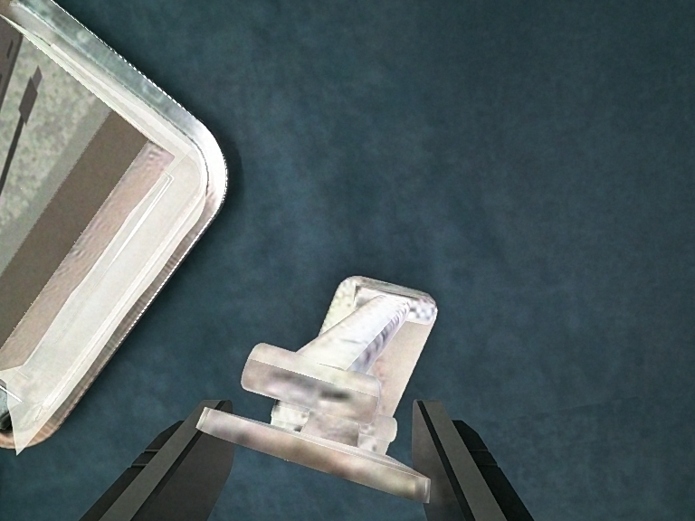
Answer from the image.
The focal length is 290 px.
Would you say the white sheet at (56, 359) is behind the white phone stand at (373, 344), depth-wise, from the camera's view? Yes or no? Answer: yes
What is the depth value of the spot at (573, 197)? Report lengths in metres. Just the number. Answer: 0.185
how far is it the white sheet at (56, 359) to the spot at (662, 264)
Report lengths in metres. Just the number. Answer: 0.391
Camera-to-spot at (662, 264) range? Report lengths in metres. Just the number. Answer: 0.189
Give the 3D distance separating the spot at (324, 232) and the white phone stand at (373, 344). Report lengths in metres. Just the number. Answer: 0.108
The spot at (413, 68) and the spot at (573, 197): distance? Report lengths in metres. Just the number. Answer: 0.130
